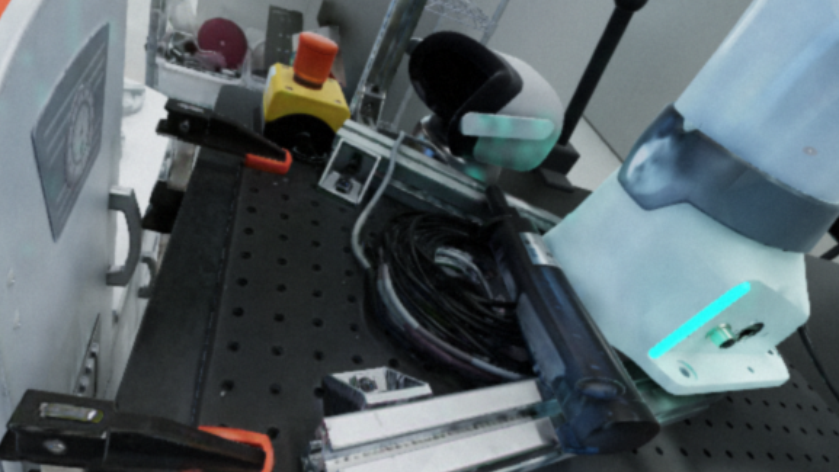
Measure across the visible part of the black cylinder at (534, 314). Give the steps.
Actual span ≈ 18.9 cm
Edge pixels: (479, 227), (621, 452)
Span in the image = √((621 - 479)² + (452 - 227)²) = 266 px
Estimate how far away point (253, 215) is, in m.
0.362
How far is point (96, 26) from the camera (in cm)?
27.8
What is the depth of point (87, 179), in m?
0.324
